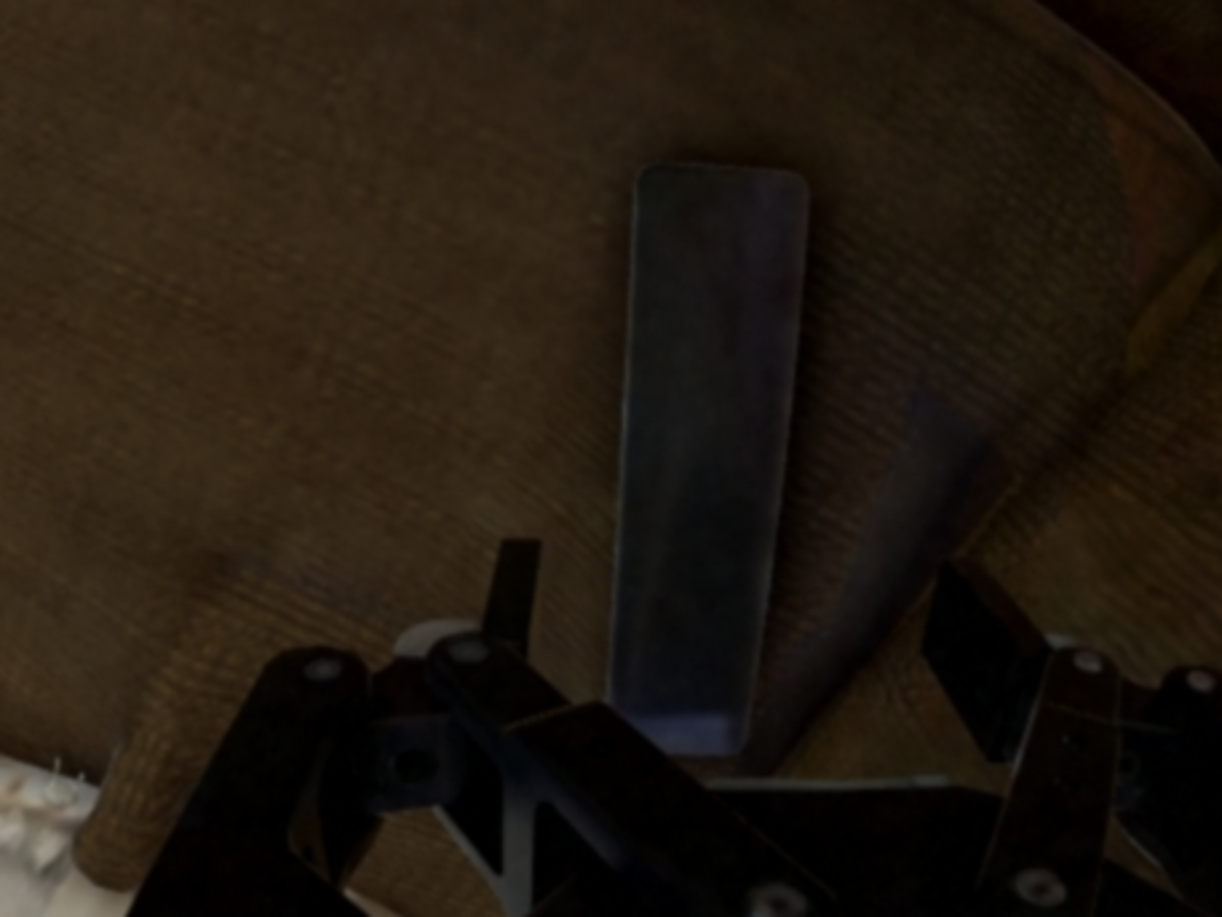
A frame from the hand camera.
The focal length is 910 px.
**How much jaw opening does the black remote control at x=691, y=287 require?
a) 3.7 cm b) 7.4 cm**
a

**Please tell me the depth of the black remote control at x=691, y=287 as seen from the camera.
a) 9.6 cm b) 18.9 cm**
b

